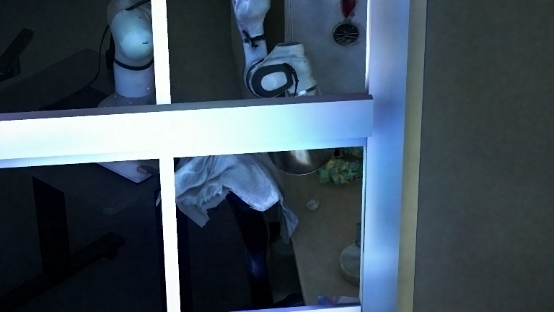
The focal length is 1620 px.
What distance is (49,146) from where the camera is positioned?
2.83 m

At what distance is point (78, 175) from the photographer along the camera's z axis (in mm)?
4495

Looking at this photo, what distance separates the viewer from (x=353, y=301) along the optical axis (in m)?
3.96

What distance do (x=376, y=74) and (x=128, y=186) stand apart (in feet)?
5.60

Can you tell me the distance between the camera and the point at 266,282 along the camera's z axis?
13.673 ft

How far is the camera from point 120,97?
14.750 ft

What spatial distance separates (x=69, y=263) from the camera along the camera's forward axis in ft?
17.16

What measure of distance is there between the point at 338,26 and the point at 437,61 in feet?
5.24

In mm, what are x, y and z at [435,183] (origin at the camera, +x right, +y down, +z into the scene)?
(319, 54, 3258)

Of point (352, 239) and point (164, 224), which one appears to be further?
point (352, 239)

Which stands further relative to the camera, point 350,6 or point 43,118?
point 350,6

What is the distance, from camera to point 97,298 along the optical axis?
5227mm

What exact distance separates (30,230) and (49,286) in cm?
42.7

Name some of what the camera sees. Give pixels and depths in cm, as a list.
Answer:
- medal (340, 37): 471.2 cm

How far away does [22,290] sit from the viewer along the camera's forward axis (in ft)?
16.89

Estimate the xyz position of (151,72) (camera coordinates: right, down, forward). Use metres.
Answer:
(-0.348, -0.230, 4.474)

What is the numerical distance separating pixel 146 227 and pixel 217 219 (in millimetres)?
246

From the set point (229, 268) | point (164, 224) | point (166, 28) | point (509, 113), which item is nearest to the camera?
point (166, 28)
